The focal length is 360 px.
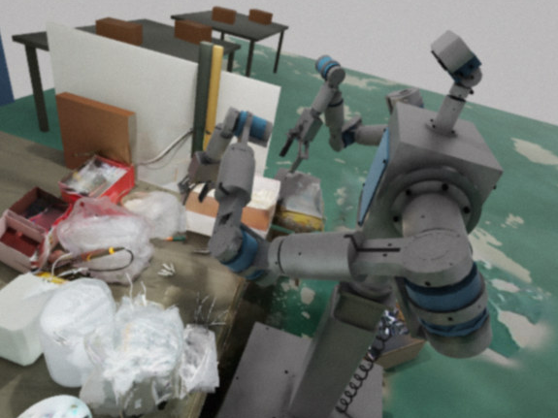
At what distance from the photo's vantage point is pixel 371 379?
4.871ft

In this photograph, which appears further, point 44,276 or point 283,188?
point 283,188

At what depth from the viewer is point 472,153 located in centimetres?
64.7

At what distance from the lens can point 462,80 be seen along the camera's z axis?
0.641 meters

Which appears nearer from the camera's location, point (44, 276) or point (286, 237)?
point (286, 237)

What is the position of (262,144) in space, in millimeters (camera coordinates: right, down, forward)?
(-37, -143, 795)

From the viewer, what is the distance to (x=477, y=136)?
0.744 m

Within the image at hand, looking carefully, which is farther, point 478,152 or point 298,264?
point 478,152

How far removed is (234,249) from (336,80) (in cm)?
74.9

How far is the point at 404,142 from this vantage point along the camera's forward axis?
626 millimetres

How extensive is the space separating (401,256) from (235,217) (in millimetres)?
298

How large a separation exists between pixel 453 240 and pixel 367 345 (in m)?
0.659

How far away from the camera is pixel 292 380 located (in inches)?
55.12

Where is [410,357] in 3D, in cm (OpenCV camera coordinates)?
(71.9, 80.9, 196.2)

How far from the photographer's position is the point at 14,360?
0.811 metres

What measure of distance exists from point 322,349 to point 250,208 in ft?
1.569

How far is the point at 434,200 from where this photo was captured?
0.578 metres
